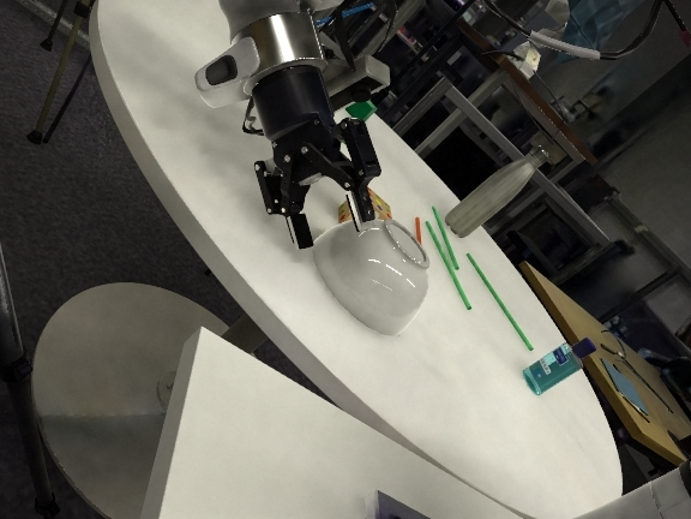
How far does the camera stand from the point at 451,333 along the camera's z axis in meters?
0.803

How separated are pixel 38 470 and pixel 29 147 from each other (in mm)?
1189

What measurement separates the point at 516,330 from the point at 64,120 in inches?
60.86

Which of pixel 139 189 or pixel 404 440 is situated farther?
pixel 139 189

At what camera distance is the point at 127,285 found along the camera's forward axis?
4.745 ft

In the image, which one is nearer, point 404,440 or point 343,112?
point 404,440

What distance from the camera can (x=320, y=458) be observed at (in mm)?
415

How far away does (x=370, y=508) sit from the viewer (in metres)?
0.411

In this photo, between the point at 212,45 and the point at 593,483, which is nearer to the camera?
the point at 593,483

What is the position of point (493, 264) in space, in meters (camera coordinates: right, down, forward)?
(0.351, 0.013, 1.338)

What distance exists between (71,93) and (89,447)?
1.323 metres

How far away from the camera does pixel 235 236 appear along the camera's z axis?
21.10 inches

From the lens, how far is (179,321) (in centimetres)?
150.4

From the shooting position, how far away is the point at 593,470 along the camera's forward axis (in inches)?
33.56

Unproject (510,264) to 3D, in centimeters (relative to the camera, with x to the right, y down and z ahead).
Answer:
(43.6, 1.4, 149.5)

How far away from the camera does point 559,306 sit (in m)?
1.596

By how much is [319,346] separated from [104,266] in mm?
1129

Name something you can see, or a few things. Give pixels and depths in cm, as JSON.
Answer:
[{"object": "metal bottle", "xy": [481, 212], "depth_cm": 122.1}, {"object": "white bowl", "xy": [360, 269], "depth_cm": 59.5}, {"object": "blue sanitizer bottle", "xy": [541, 371], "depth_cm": 89.0}]
